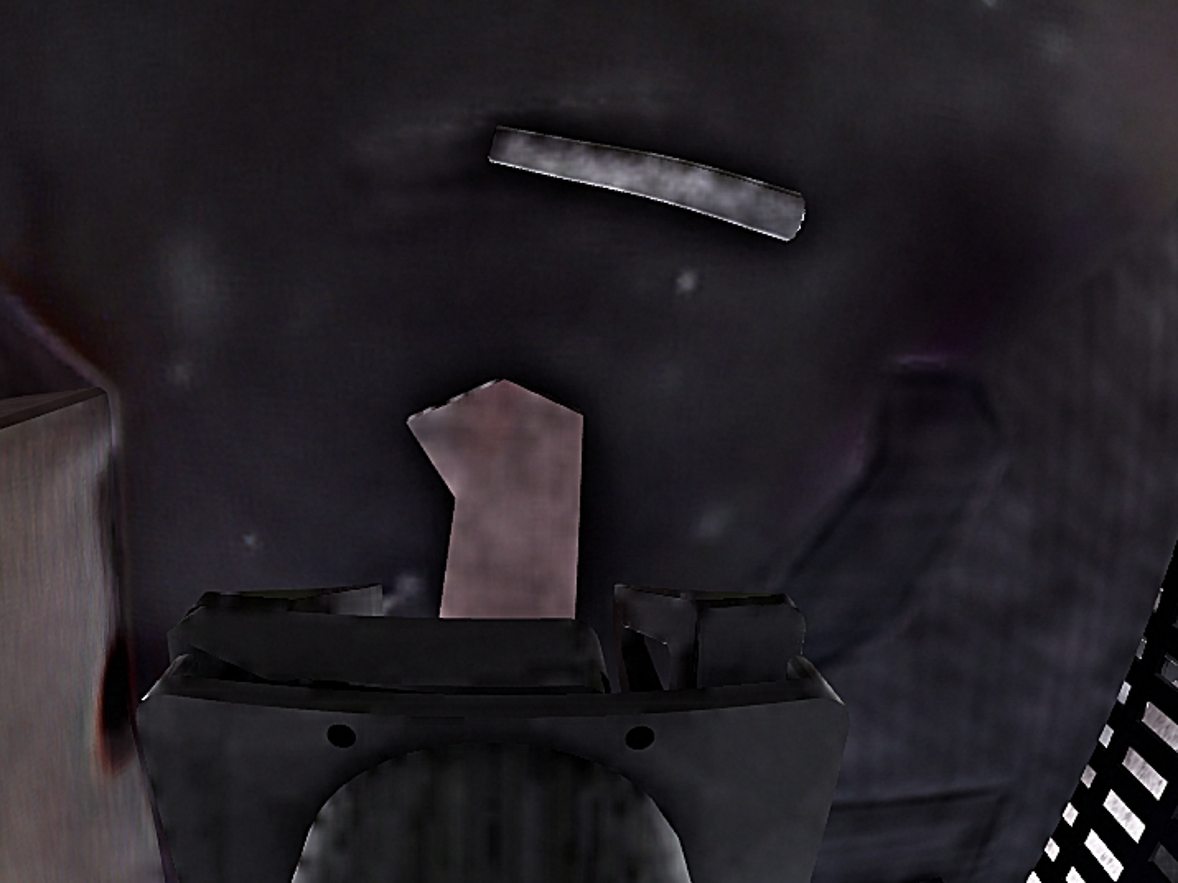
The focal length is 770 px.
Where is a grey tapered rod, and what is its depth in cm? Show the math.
Pixel: (557, 155)
Opposite edges: (492, 135), (803, 218)
Apparent span = √((803 − 492)² + (218 − 135)²) = 322 px
Physical span ≈ 7.4 cm
Distance = focal length × physical span ÷ apparent span = 770 × 7.4 ÷ 322 = 17.7 cm
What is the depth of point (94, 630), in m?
0.19
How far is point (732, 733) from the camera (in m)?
0.09
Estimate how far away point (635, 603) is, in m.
0.17
